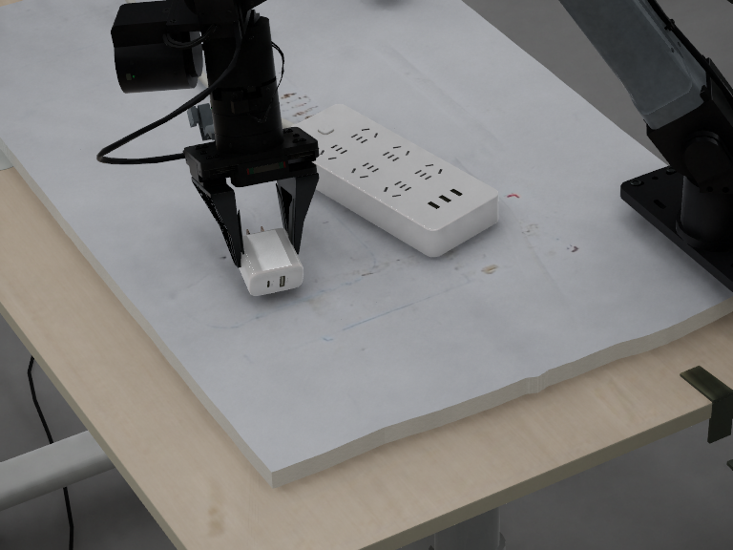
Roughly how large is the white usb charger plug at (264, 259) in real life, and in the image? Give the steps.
True size ≈ 4.8 cm
Endpoints: (241, 265), (296, 253)
Size in pixels = √((296 − 241)² + (265 − 253)²) = 56 px
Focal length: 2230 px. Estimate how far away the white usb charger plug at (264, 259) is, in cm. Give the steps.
Depth = focal length × true size / size in pixels = 2230 × 4.8 / 56 = 191.1 cm
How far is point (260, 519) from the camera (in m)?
1.696
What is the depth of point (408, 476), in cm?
173.1
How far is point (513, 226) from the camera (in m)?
1.966
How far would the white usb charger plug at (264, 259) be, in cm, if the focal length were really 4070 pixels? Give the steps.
Depth = focal length × true size / size in pixels = 4070 × 4.8 / 56 = 348.9 cm
